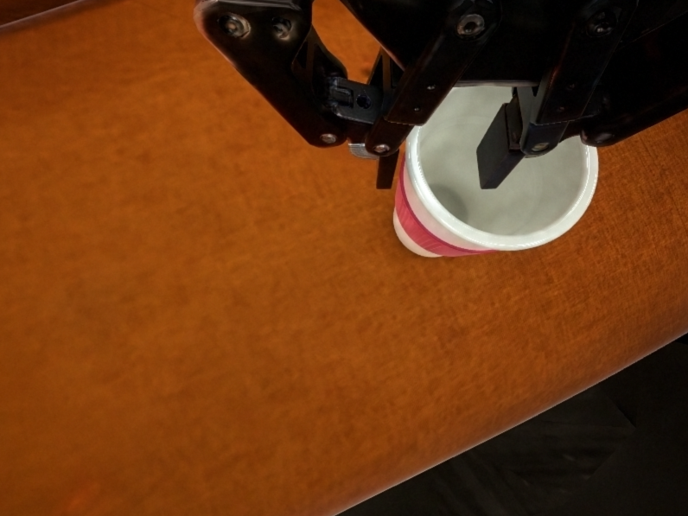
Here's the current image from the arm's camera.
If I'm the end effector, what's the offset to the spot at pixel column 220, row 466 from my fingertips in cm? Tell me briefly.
It's 15.1 cm left, 17.7 cm down and 17.5 cm forward.
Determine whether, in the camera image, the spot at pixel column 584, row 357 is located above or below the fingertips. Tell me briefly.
The spot at pixel column 584, row 357 appears below the fingertips in the camera image.
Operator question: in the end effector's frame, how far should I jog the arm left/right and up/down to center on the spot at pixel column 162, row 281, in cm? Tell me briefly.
You'd move 20.5 cm left and 3.3 cm down.
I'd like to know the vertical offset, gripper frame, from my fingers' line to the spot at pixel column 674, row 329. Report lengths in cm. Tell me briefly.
About 7.1 cm down.
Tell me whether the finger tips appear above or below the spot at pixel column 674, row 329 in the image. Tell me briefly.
In the image, the finger tips are above the spot at pixel column 674, row 329.
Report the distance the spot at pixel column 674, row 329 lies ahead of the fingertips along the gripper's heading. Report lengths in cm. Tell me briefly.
22.8 cm.
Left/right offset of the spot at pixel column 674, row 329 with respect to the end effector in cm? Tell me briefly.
Looks like 28.3 cm right.
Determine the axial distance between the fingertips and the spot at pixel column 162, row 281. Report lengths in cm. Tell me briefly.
Still 14.0 cm.
